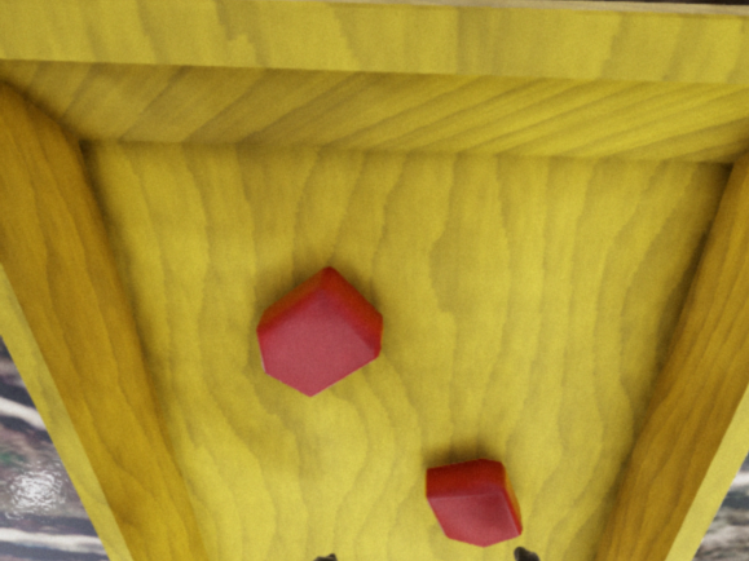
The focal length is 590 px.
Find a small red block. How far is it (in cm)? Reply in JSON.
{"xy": [474, 506], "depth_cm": 10.0}
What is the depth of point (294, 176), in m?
0.074
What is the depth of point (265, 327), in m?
0.080
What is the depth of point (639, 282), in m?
0.081
